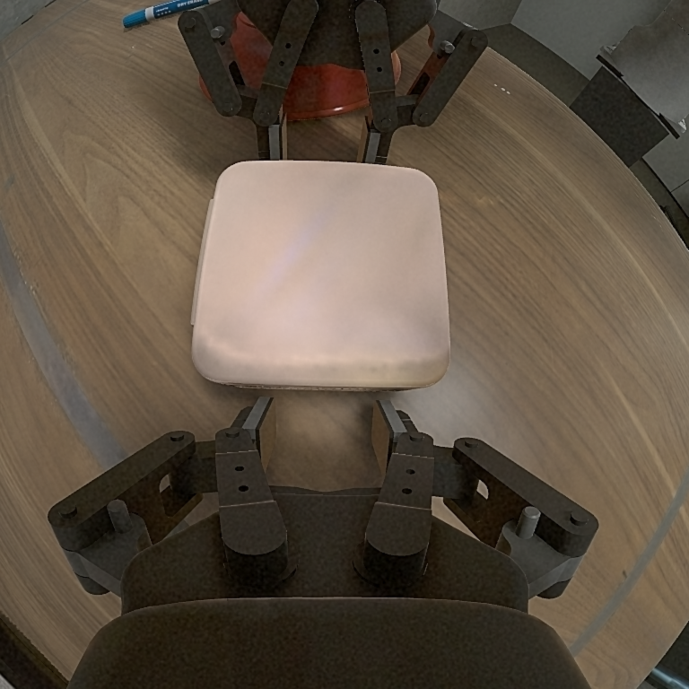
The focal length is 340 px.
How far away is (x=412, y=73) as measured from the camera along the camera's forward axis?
0.214 m

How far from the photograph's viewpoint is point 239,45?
15.4 cm

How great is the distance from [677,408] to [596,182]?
0.204m

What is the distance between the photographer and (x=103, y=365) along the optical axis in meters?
0.160

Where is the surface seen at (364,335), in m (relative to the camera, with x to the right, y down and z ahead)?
(0.007, -0.003, 0.121)

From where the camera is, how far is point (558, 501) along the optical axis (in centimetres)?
7.1

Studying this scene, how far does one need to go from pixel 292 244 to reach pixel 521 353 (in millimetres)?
141

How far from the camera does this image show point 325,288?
123 millimetres

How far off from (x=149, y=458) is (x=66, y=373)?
0.430ft

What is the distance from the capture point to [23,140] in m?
0.182

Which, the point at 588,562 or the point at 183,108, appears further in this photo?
the point at 183,108

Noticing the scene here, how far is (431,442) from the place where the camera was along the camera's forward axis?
109 mm

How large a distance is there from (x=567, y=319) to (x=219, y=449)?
20.8 cm

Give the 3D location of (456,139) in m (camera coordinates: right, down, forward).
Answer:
(0.079, -0.145, 0.203)

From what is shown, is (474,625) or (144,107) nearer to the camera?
(474,625)

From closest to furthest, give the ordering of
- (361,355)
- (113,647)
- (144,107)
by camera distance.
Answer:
(113,647) < (361,355) < (144,107)

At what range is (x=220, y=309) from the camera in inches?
4.71

